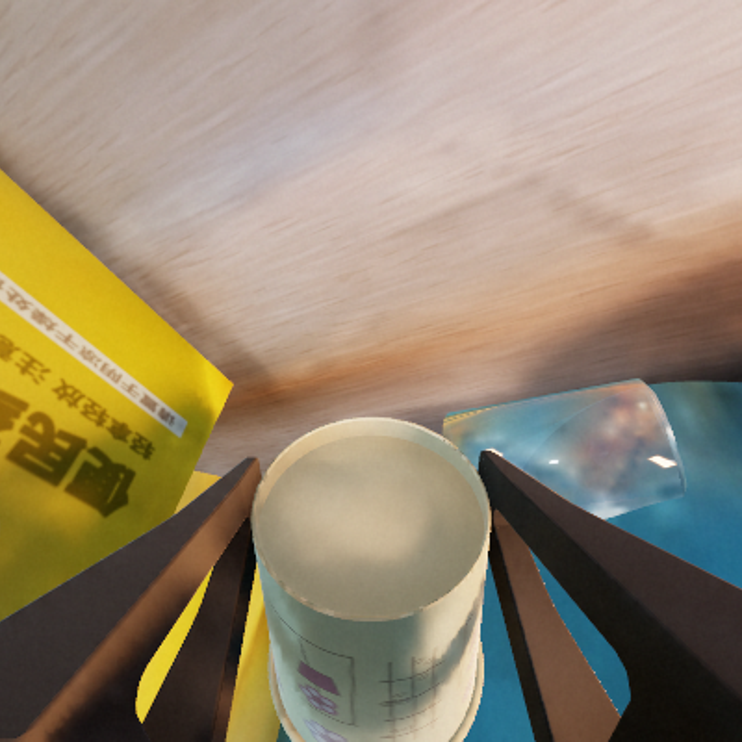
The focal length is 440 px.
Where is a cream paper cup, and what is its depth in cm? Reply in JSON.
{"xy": [383, 639], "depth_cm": 8.5}
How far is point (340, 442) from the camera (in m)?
0.127
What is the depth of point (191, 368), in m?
0.211
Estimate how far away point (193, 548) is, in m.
0.071
